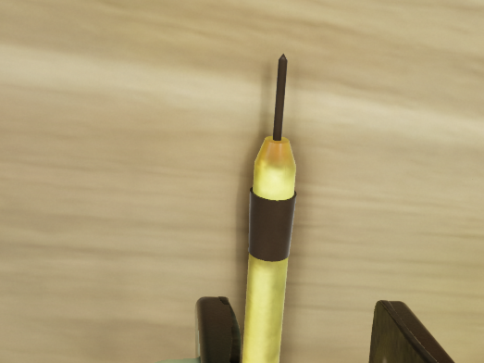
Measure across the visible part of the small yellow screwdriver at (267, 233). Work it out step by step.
True size ≈ 1.3 cm
Endpoints: (248, 233), (291, 235)
Size in pixels = √((291 - 248)² + (235 - 233)²) = 43 px
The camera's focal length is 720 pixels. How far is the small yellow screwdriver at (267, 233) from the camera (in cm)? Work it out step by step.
Distance = focal length × true size / size in pixels = 720 × 1.3 / 43 = 21.8 cm
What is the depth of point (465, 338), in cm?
24.1
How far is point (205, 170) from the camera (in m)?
0.215
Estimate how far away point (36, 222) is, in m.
0.220
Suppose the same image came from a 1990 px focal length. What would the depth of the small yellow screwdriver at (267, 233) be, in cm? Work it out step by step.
Distance = focal length × true size / size in pixels = 1990 × 1.3 / 43 = 60.2 cm
